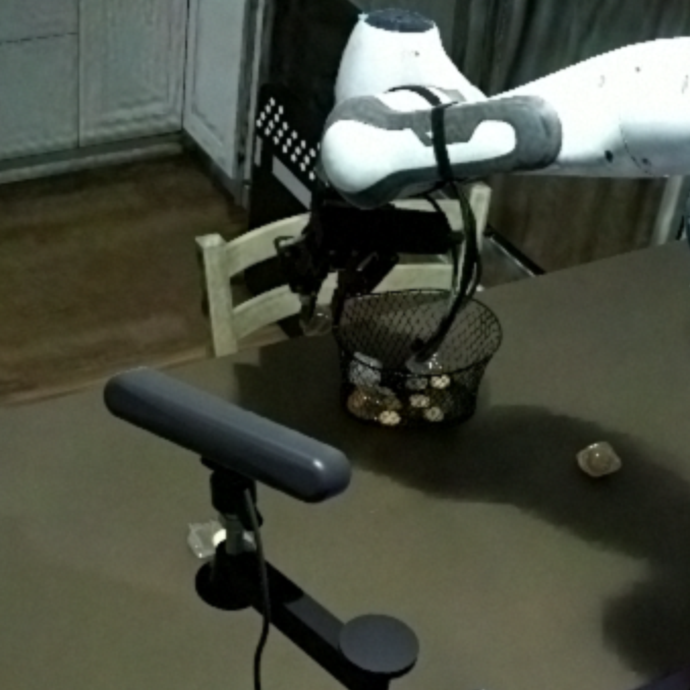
camera-nearest of the spot at (188, 324) and the spot at (581, 41)	The spot at (581, 41).
the spot at (558, 332)–the black wire basket near (467, 410) distance	0.25 m.
range to the black wire basket near (467, 410)	1.78 m.
Euclidean the spot at (477, 408)–the spot at (377, 499)	0.22 m.
the spot at (558, 332) distance from viewpoint	1.97 m.
